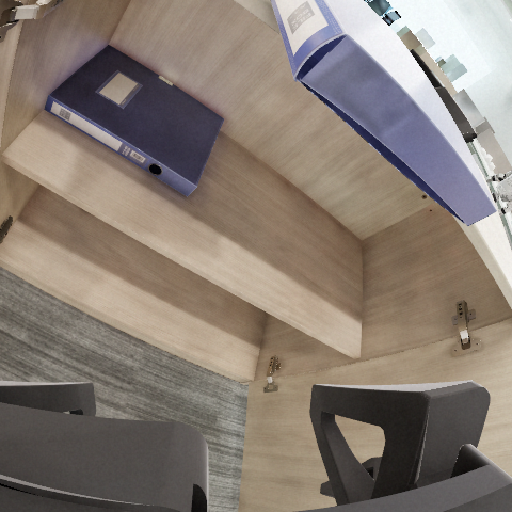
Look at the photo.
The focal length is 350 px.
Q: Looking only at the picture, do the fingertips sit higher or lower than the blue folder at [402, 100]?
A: Lower.
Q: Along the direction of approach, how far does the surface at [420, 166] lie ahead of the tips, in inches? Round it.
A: 3 in.
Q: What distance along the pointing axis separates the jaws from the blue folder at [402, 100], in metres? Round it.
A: 0.04 m.
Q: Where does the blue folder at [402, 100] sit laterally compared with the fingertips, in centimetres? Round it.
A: Right by 11 cm.
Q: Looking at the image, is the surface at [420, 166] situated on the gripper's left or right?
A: Right.
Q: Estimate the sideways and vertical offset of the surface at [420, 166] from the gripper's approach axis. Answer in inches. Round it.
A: Right by 6 in; up by 5 in.
